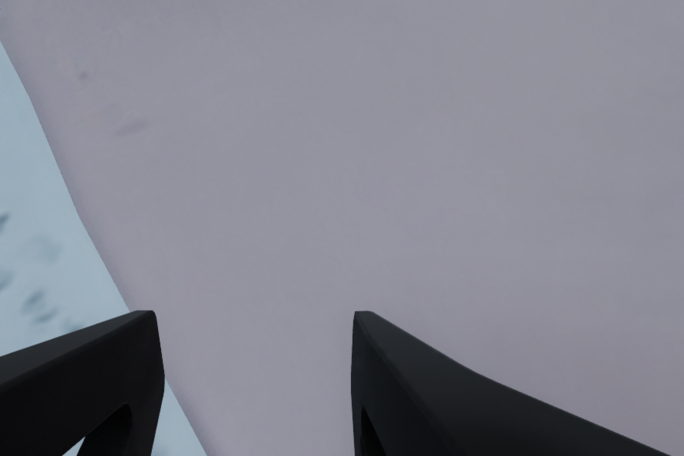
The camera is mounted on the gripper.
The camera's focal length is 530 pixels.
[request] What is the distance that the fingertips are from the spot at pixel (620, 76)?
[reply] approximately 18.9 cm
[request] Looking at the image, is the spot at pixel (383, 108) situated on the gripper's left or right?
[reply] right
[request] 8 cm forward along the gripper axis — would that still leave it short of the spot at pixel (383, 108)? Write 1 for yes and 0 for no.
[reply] 1
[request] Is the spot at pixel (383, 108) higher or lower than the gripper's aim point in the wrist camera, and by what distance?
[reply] up by 1.5 cm
